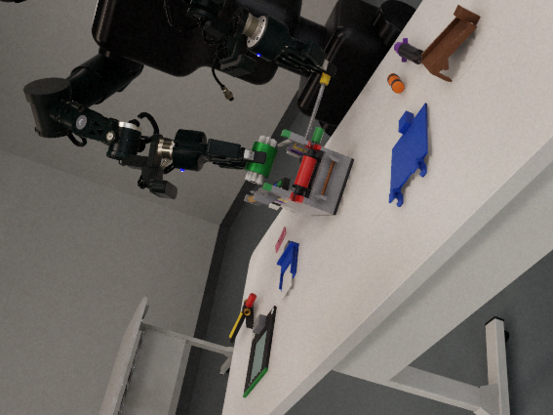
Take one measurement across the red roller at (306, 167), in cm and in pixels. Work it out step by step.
Physical size ≈ 9.0 cm
Edge pixels: (297, 195), (313, 149)
Apparent size = sqrt((313 - 297)^2 + (195 - 149)^2) = 49 px
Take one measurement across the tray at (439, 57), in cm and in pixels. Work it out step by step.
Physical size ≈ 10.4 cm
Edge pixels: (433, 75), (464, 7)
Apparent size = sqrt((464 - 433)^2 + (75 - 7)^2) = 75 px
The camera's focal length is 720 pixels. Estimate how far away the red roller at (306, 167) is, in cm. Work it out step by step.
Distance from the camera = focal length * physical size / apparent size = 720 * 9.0 / 49 = 132.2 cm
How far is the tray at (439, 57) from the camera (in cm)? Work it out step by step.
Distance from the camera = focal length * physical size / apparent size = 720 * 10.4 / 75 = 99.8 cm
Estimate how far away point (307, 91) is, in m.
1.65
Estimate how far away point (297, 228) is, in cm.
157.4
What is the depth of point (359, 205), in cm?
124.4
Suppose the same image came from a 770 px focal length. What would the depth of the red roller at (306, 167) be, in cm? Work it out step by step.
Distance from the camera = focal length * physical size / apparent size = 770 * 9.0 / 49 = 141.4 cm
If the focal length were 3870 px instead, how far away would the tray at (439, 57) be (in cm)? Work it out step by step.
Distance from the camera = focal length * physical size / apparent size = 3870 * 10.4 / 75 = 536.6 cm
